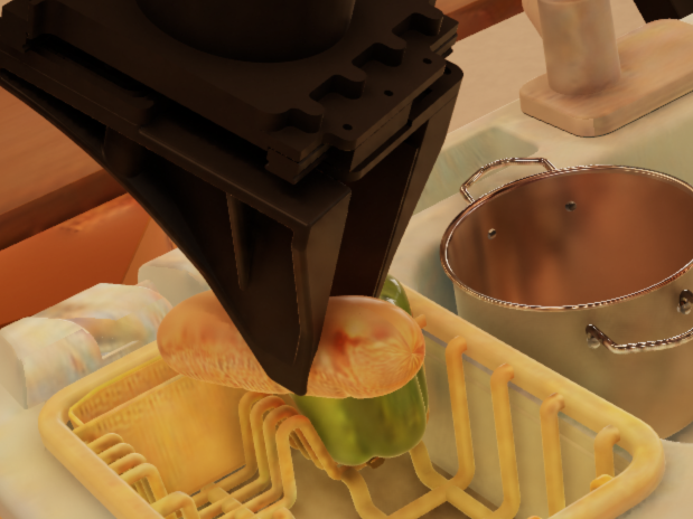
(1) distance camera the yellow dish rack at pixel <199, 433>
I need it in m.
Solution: 0.617 meters
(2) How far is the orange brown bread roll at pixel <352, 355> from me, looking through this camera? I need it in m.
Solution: 0.492 meters
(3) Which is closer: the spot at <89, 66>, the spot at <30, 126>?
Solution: the spot at <89, 66>
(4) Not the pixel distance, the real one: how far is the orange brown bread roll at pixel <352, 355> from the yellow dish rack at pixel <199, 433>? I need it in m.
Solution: 0.139 meters
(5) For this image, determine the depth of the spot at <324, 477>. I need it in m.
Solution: 0.648 meters
